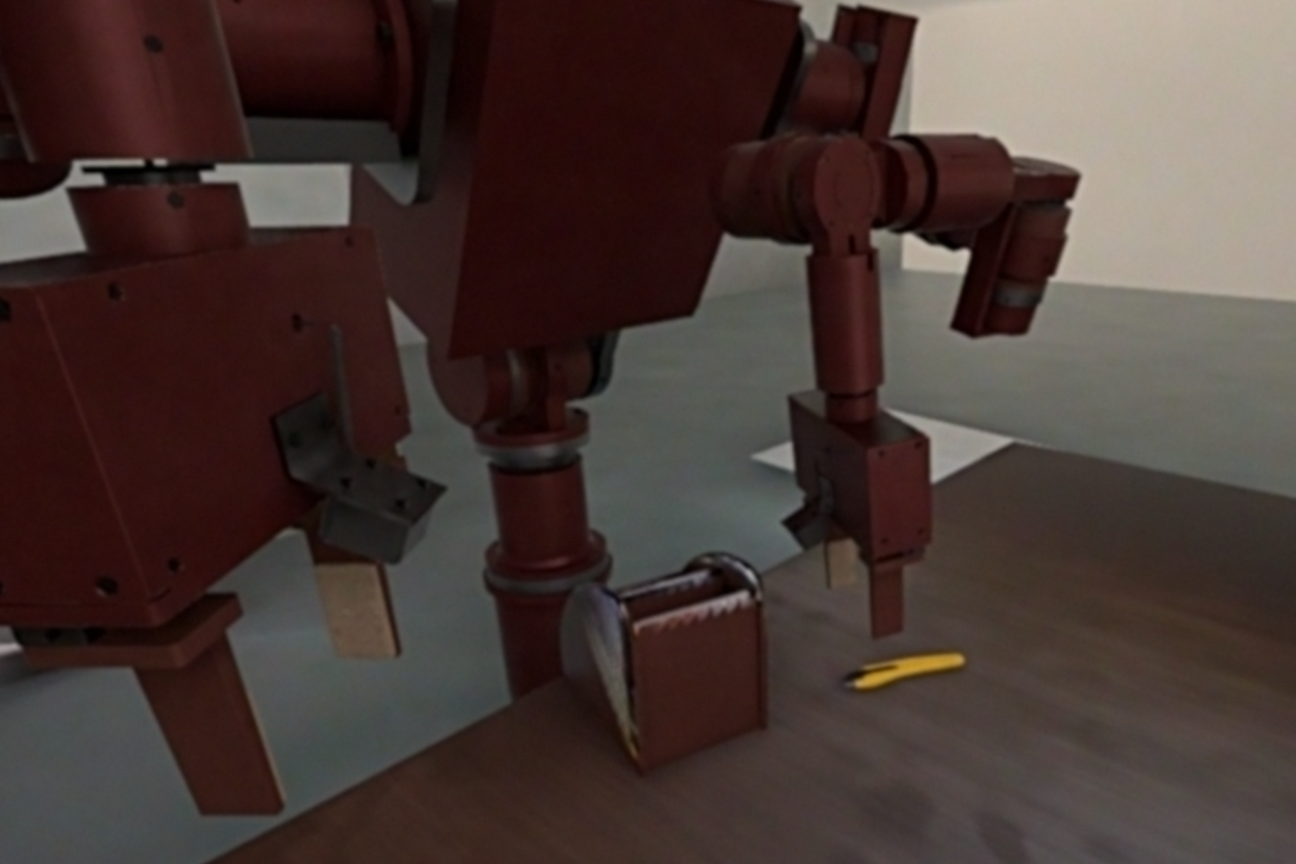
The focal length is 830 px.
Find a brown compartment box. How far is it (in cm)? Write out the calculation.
Position in the image: (687, 696)
Opposite edges: (651, 579), (696, 753)
Size in pixels = sqrt((696 - 651)^2 + (753 - 579)^2) = 180 px
True size ≈ 12.4 cm
Depth = focal length * true size / size in pixels = 830 * 12.4 / 180 = 57.2 cm
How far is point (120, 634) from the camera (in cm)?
19.6
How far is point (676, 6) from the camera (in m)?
0.596
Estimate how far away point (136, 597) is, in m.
0.181
